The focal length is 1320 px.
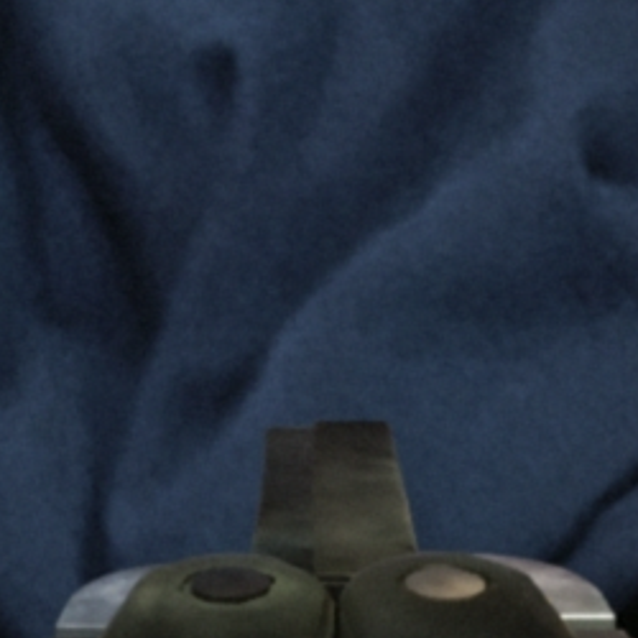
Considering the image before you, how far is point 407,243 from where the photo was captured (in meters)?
0.156

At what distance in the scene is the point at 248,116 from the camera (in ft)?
0.504

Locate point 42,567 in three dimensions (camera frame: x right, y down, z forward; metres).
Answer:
(-0.031, 0.027, 0.149)

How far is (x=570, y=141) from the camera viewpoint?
163 millimetres

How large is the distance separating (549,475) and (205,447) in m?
0.038

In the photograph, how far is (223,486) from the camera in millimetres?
142

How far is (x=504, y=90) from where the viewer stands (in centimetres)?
16.6

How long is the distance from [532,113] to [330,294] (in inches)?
1.42

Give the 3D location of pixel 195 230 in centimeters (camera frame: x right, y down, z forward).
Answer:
(-1.5, -1.1, 15.7)

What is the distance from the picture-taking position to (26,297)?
16.3cm

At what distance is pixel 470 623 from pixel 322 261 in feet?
0.286

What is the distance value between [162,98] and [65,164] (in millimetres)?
18

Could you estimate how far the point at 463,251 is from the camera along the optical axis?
15.7 centimetres

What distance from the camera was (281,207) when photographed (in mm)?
154

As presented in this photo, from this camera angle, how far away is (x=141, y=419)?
151 mm

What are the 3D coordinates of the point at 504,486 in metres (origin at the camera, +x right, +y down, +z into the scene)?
(0.020, 0.018, 0.142)
